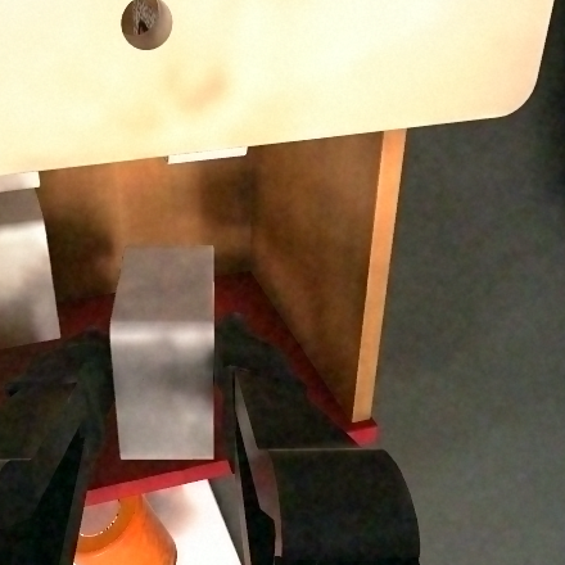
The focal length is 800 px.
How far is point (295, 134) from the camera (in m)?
0.146
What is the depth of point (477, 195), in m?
0.307
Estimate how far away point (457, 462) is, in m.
0.388
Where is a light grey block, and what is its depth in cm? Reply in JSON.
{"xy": [154, 326], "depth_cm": 16.2}
